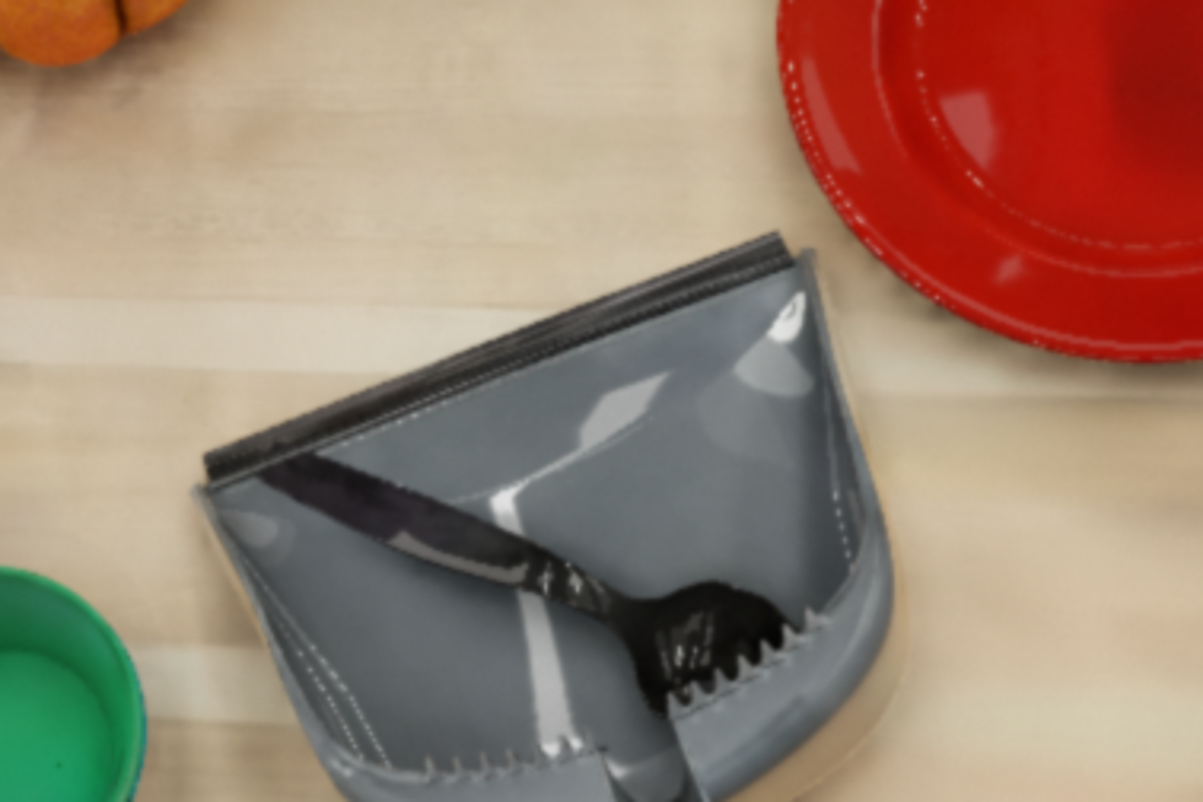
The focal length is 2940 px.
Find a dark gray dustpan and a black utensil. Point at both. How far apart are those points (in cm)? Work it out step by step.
Dark gray dustpan: pixel (472, 676), depth ≈ 102.7 cm
Black utensil: pixel (698, 644), depth ≈ 101.9 cm
Offset in the image plane ≈ 7.9 cm
Depth offset = 102.7 - 101.9 = 0.8 cm
Straight-line distance = √(offset in the image plane² + depth offset²) = √(7.9² + 0.8²) = 7.9 cm
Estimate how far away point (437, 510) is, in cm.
104.1
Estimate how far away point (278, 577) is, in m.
1.053
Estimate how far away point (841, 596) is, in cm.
94.9
